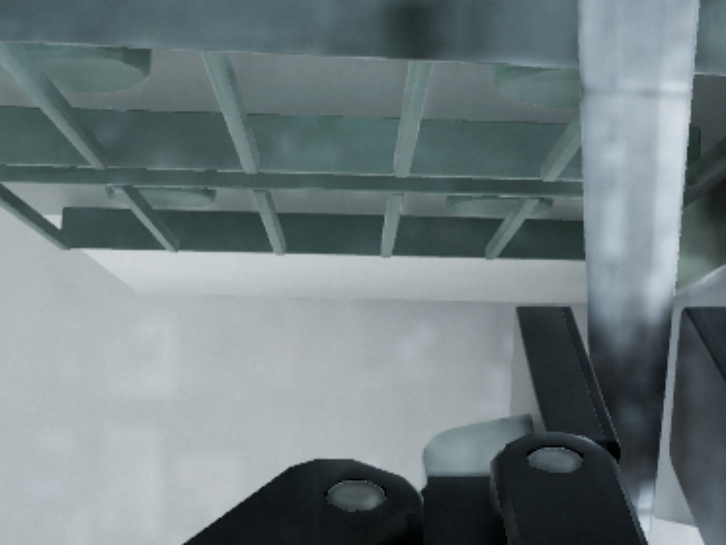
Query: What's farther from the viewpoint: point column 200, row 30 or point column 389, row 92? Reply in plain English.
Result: Between point column 200, row 30 and point column 389, row 92, the object deeper in the scene is point column 389, row 92.
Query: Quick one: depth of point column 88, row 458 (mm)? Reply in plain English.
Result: The distance from the camera to point column 88, row 458 is 1939 mm.
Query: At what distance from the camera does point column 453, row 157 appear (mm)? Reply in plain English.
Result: Point column 453, row 157 sits 861 mm from the camera.
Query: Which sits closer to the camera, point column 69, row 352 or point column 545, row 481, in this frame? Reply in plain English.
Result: Between point column 69, row 352 and point column 545, row 481, the one more in the foreground is point column 545, row 481.
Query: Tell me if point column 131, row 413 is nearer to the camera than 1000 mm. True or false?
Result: False
